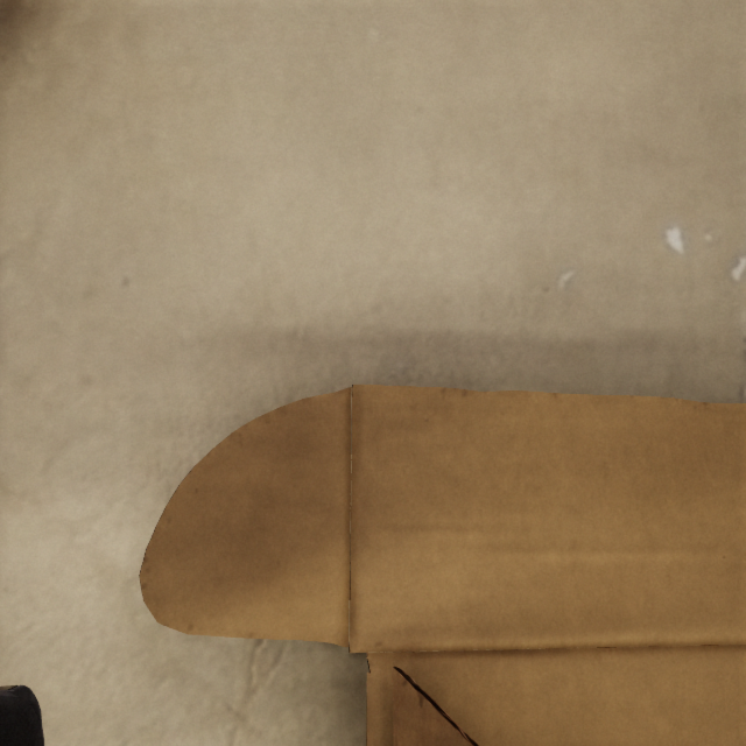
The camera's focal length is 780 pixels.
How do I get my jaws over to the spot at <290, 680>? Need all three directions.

Roughly 2.4 centimetres left, 8.1 centimetres down and 7.3 centimetres forward.

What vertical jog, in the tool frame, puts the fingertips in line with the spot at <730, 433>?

For the arm to point straight at the spot at <730, 433>, its up/down shift in the end effector's frame is 2.0 centimetres down.

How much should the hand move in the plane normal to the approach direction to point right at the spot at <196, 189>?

Just 4.9 centimetres left and 2.0 centimetres up.

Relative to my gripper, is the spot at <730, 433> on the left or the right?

Right for the spot at <730, 433>.

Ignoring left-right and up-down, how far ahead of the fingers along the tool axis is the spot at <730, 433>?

The spot at <730, 433> is 8.3 centimetres ahead.

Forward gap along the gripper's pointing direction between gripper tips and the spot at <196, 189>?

Roughly 13.7 centimetres.

